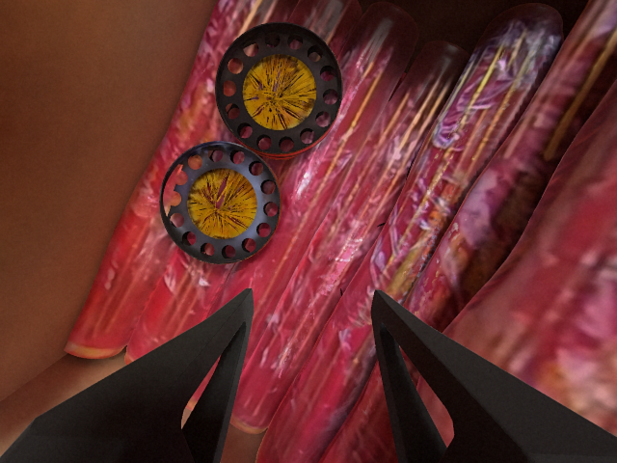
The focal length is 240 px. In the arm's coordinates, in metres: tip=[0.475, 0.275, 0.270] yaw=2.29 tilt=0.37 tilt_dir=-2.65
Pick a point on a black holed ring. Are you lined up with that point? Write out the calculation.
Black holed ring: pixel (218, 259)
Going straight down, the gripper lands at: (295, 235)
Offset right in the picture ≈ -0.107 m
Offset up in the picture ≈ -0.037 m
Picture right, in the arm's axes = (cos(yaw), sin(yaw)) = (cos(2.29), sin(2.29)) = (-0.659, 0.752)
Picture up, in the arm's axes = (-sin(yaw), cos(yaw)) = (-0.752, -0.659)
Move = offset right · picture right + offset up · picture up = -0.107 · (-0.659, 0.752) + (-0.037) · (-0.752, -0.659) = (0.098, -0.056) m
New position = tip + move = (0.475, 0.275) + (0.098, -0.056) = (0.573, 0.219) m
Distance to move = √(0.098² + (-0.056)²) = 0.113 m
Lined up (within 0.02 m)? 0.113 ≥ 0.02, so no
